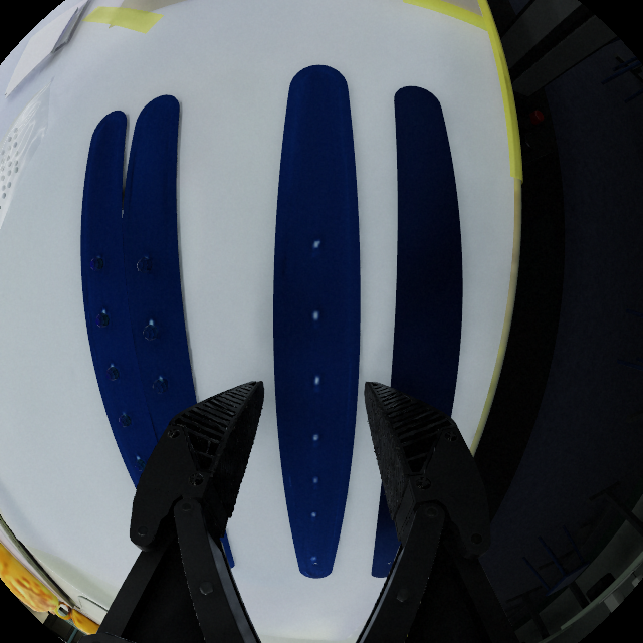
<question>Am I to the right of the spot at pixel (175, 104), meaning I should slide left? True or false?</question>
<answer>true</answer>
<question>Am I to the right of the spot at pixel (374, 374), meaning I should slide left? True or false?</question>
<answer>false</answer>
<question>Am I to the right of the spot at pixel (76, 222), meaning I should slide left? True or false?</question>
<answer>true</answer>
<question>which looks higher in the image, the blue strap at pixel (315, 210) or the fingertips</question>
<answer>The blue strap at pixel (315, 210) is higher in the image.</answer>
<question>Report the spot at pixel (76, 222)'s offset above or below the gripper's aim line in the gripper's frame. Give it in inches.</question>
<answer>The gripper should go 3.9 inches up.</answer>
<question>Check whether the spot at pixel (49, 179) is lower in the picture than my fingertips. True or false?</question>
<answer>False.</answer>
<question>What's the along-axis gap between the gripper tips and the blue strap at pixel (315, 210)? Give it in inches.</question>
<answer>About 0.9 inches, forward only.</answer>
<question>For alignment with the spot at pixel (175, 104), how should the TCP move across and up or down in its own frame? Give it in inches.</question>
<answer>Go 3.4 inches left and 6.4 inches up.</answer>
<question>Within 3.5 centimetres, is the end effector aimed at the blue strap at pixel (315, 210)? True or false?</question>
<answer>false</answer>
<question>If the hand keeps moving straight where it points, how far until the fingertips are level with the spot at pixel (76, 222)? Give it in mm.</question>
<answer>29 millimetres or so.</answer>
